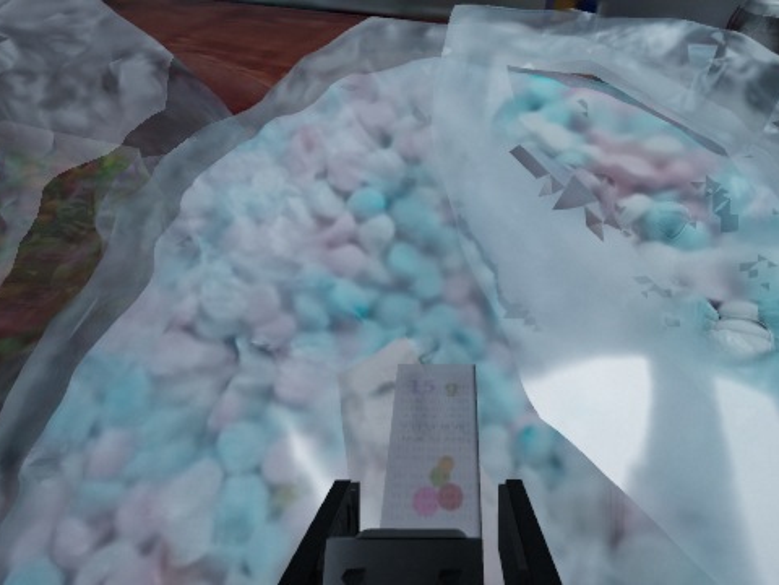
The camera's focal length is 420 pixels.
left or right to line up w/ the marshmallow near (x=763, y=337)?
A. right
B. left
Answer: A
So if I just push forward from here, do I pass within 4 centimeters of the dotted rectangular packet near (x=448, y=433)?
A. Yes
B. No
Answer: A
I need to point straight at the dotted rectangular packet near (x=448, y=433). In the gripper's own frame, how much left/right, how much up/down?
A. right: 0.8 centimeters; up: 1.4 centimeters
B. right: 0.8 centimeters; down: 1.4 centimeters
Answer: A
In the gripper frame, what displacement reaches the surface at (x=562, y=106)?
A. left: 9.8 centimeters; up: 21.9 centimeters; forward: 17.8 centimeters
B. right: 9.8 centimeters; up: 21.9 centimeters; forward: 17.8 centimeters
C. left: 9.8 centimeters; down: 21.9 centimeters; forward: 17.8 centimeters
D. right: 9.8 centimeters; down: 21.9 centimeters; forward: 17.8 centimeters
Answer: B
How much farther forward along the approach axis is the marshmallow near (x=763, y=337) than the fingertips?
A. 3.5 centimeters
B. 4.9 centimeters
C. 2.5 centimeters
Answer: B
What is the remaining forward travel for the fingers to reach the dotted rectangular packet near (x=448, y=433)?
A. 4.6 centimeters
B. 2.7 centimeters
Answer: A
